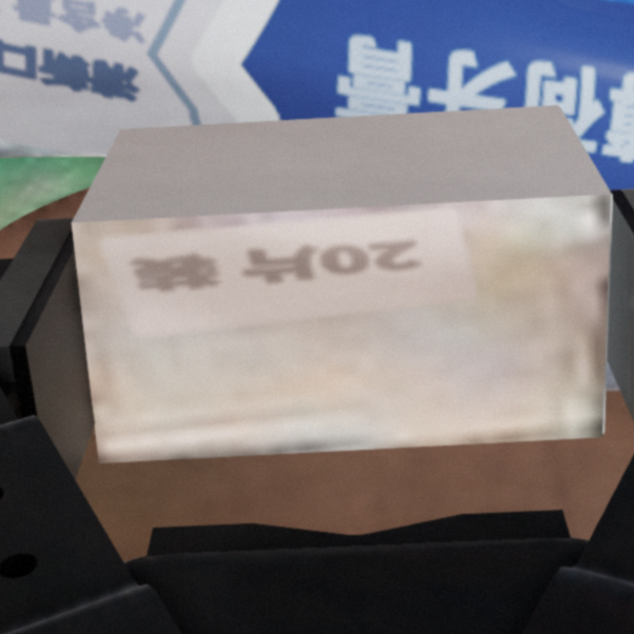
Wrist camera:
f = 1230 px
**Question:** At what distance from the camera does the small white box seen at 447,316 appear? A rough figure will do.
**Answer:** 6 inches.

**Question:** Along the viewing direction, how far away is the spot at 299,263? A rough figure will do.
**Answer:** 6 inches.

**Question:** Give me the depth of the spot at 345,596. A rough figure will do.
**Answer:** 3 inches.

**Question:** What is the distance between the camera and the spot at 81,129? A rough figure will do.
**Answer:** 9 inches.

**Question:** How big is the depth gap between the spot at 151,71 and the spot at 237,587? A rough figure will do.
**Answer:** 5 inches.

